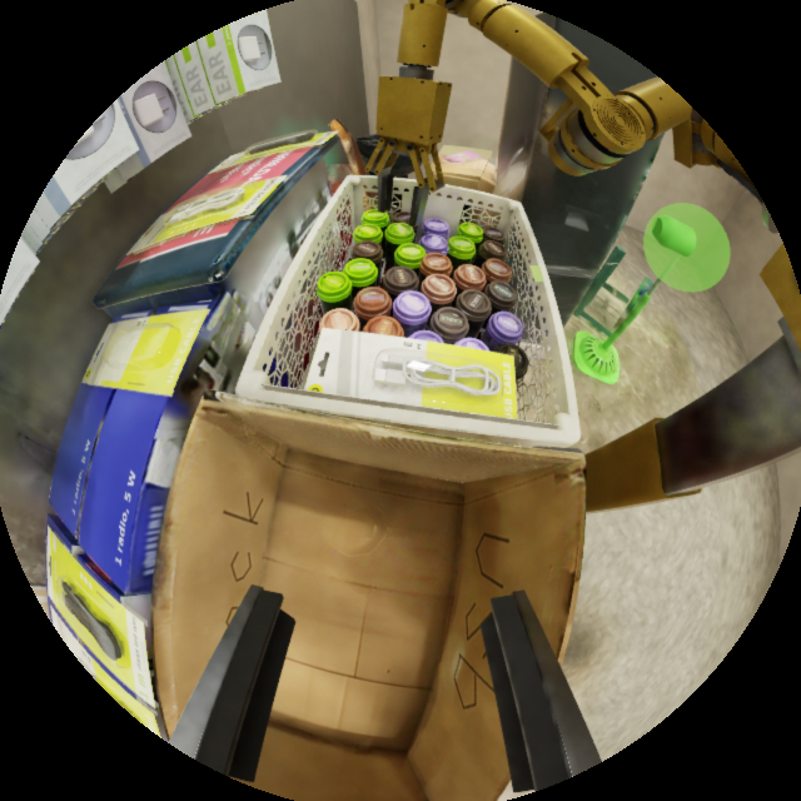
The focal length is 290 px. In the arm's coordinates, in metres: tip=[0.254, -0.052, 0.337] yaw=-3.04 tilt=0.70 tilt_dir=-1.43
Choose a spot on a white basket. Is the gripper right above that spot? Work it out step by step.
White basket: pixel (476, 427)
Spot straight below the gripper: (403, 543)
Gap right in the picture ≈ 0.062 m
Gap up in the picture ≈ 0.101 m
Picture right, in the arm's axes = (cos(yaw), sin(yaw)) = (cos(-3.04), sin(-3.04)) = (-0.995, -0.101)
Picture up, in the arm's axes = (-sin(yaw), cos(yaw)) = (0.101, -0.995)
Move = gap right * picture right + gap up * picture up = 0.062 * (-0.995, -0.101) + 0.101 * (0.101, -0.995) = (-0.051, -0.107) m
Target = tip + move = (0.254, -0.052) + (-0.051, -0.107) = (0.203, -0.159) m
Distance to move = sqrt((-0.051)^2 + (-0.107)^2) = 0.119 m
Lined up (within 0.02 m)? 0.119 >= 0.02, so no
